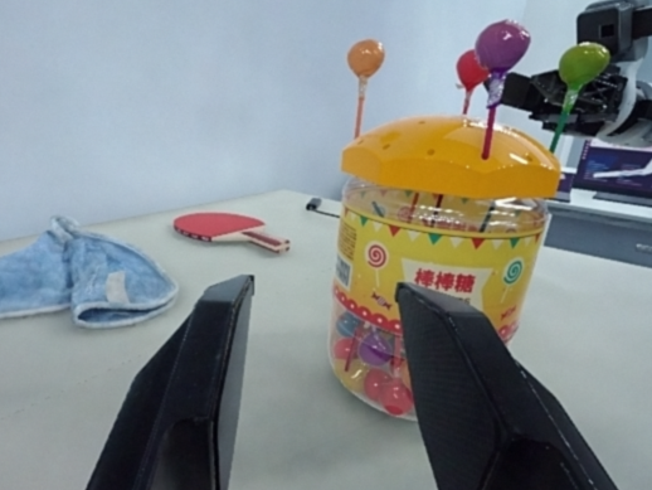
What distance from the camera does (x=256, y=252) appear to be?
63.5 centimetres

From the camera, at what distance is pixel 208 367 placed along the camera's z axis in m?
0.059

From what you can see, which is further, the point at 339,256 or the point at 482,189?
the point at 339,256

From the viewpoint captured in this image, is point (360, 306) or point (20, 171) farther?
point (20, 171)

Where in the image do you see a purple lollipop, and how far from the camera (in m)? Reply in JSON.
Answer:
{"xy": [499, 53], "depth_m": 0.231}

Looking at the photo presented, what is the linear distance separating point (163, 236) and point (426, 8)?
4.902 feet

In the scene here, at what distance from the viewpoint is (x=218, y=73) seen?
2.827 ft

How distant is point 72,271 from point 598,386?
0.546 metres

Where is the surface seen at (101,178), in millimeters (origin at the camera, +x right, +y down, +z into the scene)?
(-409, -121, 693)

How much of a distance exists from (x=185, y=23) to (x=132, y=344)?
0.665 metres

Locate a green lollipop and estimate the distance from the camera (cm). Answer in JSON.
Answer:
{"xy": [587, 68], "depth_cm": 28.3}

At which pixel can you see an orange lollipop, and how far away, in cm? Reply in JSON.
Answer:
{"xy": [359, 56], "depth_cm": 30.3}

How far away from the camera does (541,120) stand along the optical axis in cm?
44.5

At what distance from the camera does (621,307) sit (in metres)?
0.582

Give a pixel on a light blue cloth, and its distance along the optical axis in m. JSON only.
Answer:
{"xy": [61, 280], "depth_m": 0.431}

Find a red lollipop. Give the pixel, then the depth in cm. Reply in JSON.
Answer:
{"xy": [466, 66], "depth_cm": 35.0}

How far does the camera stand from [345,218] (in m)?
0.312

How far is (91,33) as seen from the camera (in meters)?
0.621

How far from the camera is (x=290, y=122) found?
3.650 ft

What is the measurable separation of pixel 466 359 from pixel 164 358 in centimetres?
5.0

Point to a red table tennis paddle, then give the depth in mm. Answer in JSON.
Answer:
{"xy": [244, 228], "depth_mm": 699}

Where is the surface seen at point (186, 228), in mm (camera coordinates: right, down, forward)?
(-241, -28, 673)
